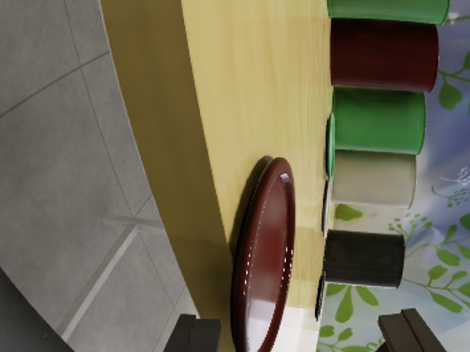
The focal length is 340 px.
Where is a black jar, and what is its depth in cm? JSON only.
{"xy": [384, 260], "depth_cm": 54.8}
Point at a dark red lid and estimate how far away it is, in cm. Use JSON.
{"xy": [258, 298], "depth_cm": 12.3}
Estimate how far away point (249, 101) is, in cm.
10.4
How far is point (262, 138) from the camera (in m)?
0.12
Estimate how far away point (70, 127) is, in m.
0.88
